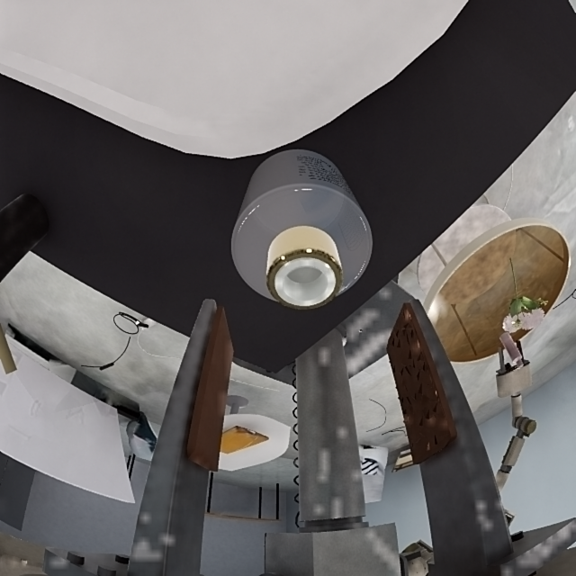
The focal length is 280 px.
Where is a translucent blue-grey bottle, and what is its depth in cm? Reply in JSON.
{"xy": [301, 197], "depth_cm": 10.9}
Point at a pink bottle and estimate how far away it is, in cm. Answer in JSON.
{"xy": [510, 350], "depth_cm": 74.4}
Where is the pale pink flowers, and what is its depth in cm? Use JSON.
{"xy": [524, 302], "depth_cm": 65.4}
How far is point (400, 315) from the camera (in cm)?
9.0
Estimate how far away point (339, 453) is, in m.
0.566
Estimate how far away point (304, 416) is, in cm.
67.0
